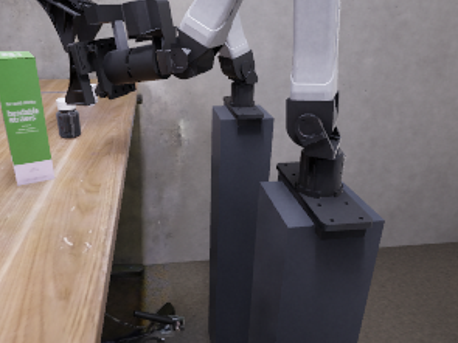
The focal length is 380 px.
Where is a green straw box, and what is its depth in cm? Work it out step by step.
Position in the image: (14, 84)
Edge pixels: (8, 51), (41, 181)
Apparent size = sqrt((41 - 8)**2 + (181 - 51)**2) = 134 px
Real size ~ 20.6 cm
Depth = focal length * real size / apparent size = 380 * 20.6 / 134 = 58.4 cm
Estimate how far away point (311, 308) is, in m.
0.57
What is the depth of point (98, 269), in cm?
42.4
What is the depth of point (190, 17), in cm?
53.0
